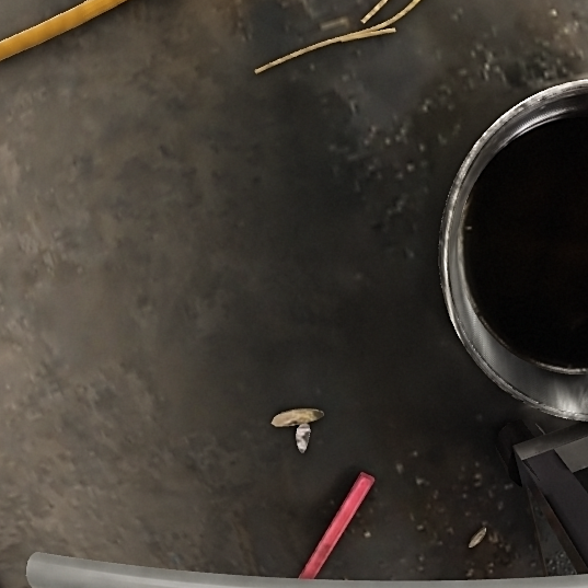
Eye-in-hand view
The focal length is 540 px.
depth to point (556, 339) = 343 millimeters
point (484, 262) camera distance = 342 millimeters
point (385, 33) range from camera = 349 millimeters
depth at point (166, 576) = 114 millimeters
point (531, 125) → point (512, 441) length = 218 millimeters
